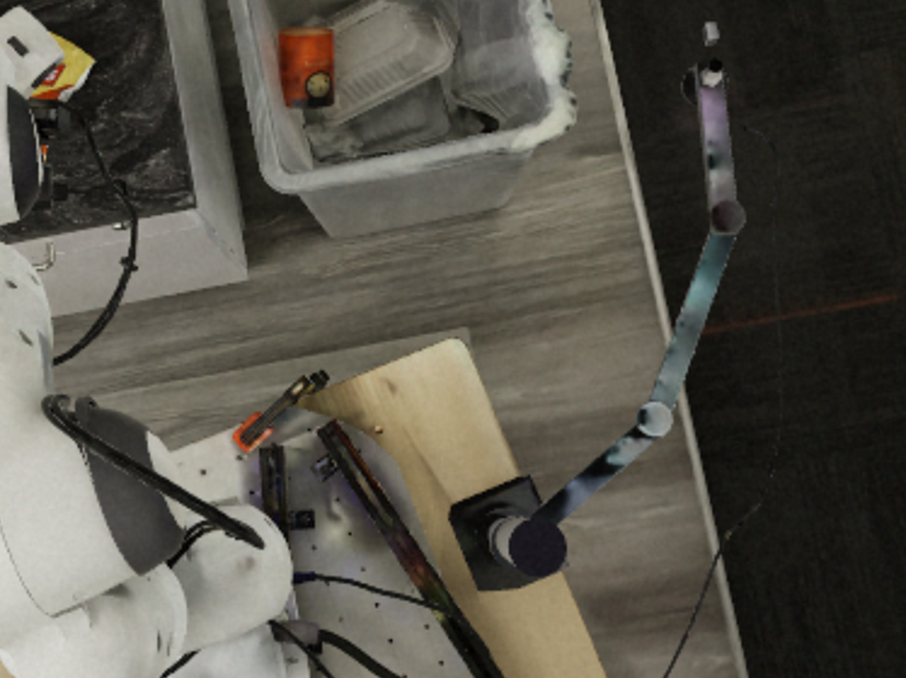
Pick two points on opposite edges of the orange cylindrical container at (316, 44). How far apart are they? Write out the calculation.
Real size: about 11.7 cm
Opposite edges: (306, 26), (306, 108)
Apparent size = 108 - 26 = 82 px
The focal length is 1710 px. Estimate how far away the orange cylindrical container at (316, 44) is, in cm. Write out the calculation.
Distance = focal length * real size / apparent size = 1710 * 11.7 / 82 = 244.0 cm
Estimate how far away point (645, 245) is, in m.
2.667
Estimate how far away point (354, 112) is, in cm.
244.2
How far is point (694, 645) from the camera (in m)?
2.554
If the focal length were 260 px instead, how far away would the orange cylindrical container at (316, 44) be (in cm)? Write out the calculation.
Distance = focal length * real size / apparent size = 260 * 11.7 / 82 = 37.1 cm
